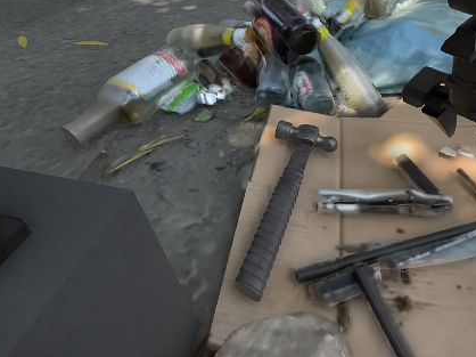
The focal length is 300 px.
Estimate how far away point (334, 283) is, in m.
0.363
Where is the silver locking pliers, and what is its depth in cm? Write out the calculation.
Position in the image: (329, 197)
Opposite edges: (316, 198), (452, 203)
Span in the image = √((452 − 316)² + (203 − 198)²) = 136 px
Actual span ≈ 19.8 cm
Distance = focal length × actual span / span in the image = 300 × 19.8 / 136 = 43.7 cm
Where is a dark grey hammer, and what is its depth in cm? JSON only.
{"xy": [257, 266], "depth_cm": 35.3}
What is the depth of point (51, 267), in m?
0.157
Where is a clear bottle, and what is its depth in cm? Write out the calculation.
Position in the image: (304, 81)
Opposite edges: (291, 90), (325, 78)
Span in the image = √((325 − 291)² + (90 − 78)²) = 36 px
Actual span ≈ 8.0 cm
Distance = focal length × actual span / span in the image = 300 × 8.0 / 36 = 66.7 cm
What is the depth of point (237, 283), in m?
0.344
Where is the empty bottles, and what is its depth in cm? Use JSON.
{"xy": [280, 22], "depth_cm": 63.3}
